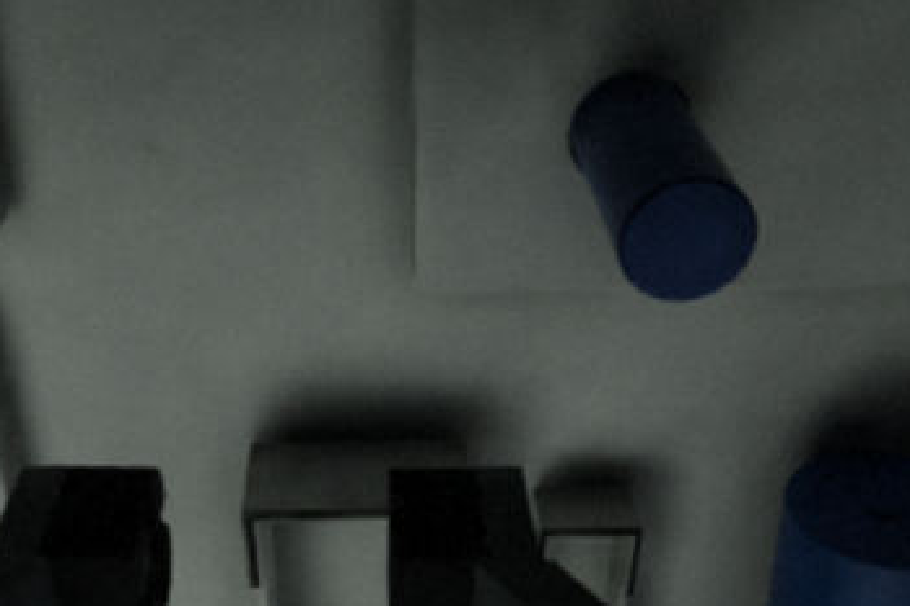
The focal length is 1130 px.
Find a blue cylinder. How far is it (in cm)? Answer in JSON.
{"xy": [636, 146], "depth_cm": 13.8}
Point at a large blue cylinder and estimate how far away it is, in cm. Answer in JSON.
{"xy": [906, 542], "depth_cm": 18.8}
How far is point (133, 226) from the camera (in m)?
0.184
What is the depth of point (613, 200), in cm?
13.6
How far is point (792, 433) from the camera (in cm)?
20.7
